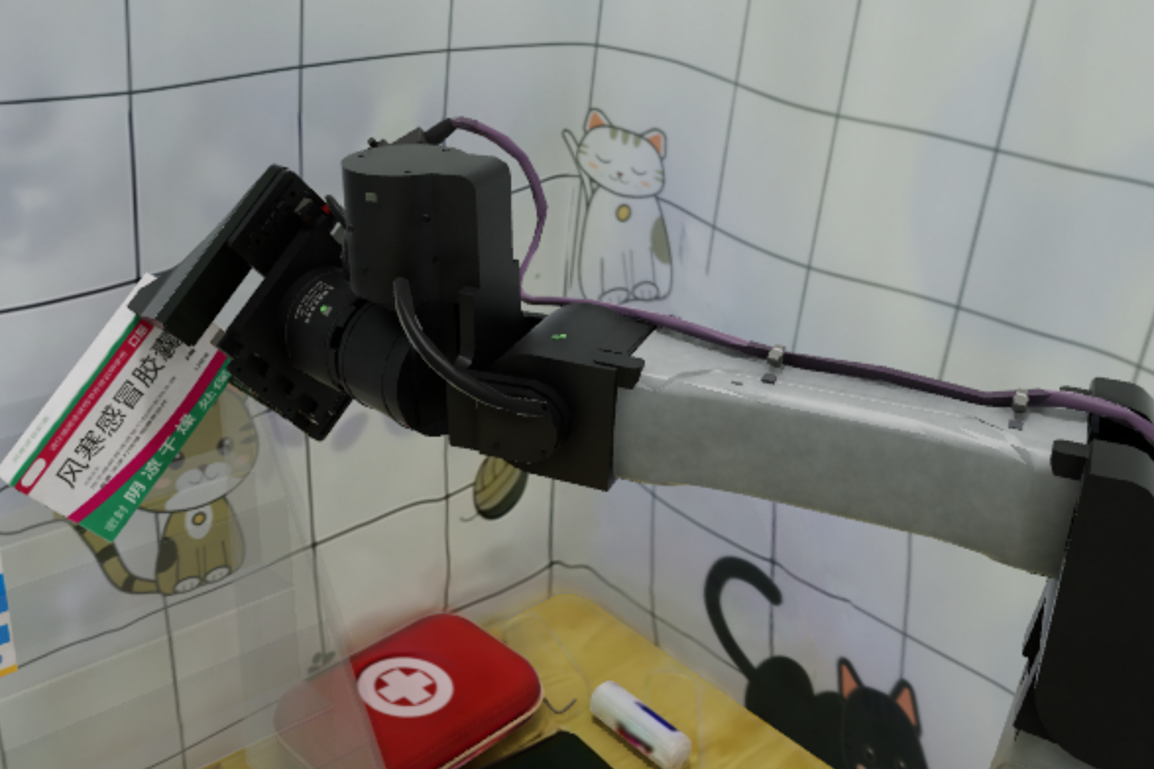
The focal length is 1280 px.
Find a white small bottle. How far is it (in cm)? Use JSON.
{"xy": [622, 718], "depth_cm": 97.5}
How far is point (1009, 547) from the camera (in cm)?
48.6
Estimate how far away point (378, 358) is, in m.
0.58
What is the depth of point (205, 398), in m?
0.73
